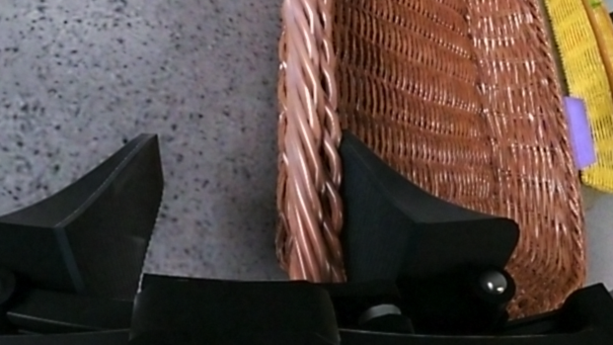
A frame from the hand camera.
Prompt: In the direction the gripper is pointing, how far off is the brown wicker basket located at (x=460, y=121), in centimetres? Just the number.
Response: 10.1

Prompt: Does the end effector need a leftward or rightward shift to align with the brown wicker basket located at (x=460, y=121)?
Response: right

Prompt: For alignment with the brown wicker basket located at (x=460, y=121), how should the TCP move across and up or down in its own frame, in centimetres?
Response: right by 13.5, then down by 4.8

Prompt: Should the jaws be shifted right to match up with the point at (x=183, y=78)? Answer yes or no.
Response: No.

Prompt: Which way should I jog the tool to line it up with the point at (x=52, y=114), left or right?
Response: left

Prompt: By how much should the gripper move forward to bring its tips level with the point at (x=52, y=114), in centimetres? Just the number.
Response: 1.5

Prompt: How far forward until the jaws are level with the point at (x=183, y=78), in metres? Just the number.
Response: 0.049

